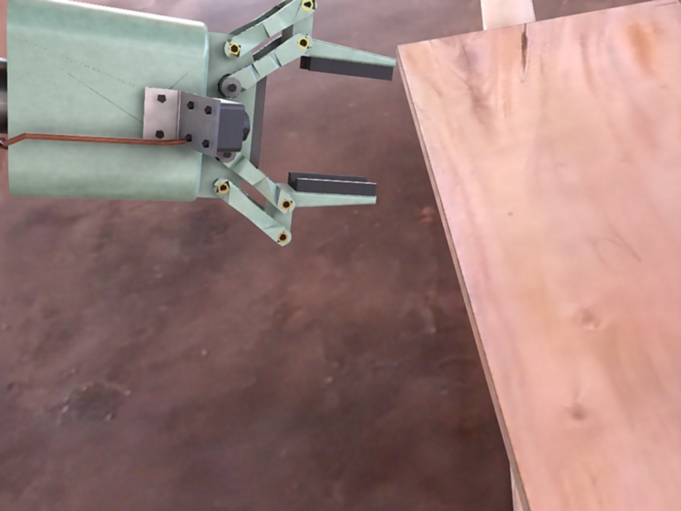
| the spot at (x=611, y=32) depth (from camera) | 59 centimetres. |
| the spot at (x=562, y=263) depth value | 44 centimetres. |
| 3D dist the spot at (x=636, y=51) to the spot at (x=522, y=438) | 36 centimetres. |
| the spot at (x=636, y=51) depth estimate | 57 centimetres. |
| farther item, the spot at (x=522, y=438) vs the spot at (x=630, y=193) | The spot at (x=630, y=193). |
| camera range to the spot at (x=671, y=293) | 41 centimetres. |
| range to the spot at (x=212, y=177) | 38 centimetres. |
| spatial distance the spot at (x=671, y=293) to the spot at (x=212, y=177) | 28 centimetres. |
